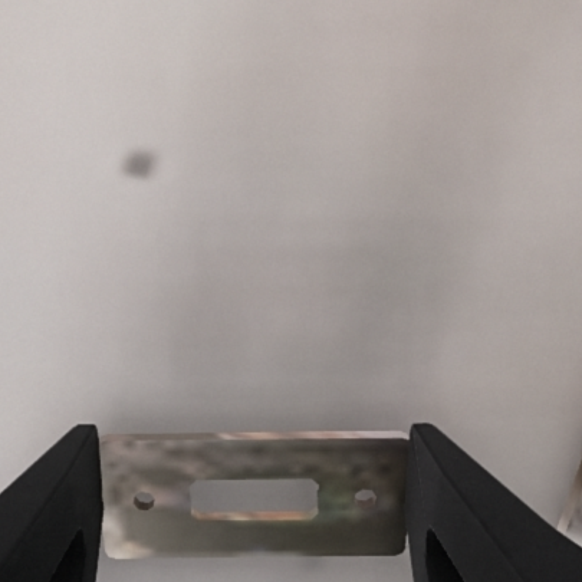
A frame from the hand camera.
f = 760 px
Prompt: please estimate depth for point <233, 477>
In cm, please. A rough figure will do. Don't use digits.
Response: eleven centimetres

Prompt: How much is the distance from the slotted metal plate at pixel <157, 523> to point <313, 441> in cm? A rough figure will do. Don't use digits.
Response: three centimetres

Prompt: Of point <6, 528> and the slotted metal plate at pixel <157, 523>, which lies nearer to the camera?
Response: point <6, 528>

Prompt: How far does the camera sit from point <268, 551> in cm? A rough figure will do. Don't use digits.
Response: twelve centimetres

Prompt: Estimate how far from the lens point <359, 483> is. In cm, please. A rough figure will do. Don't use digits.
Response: eleven centimetres

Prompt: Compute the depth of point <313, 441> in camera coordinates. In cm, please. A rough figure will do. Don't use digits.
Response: eleven centimetres

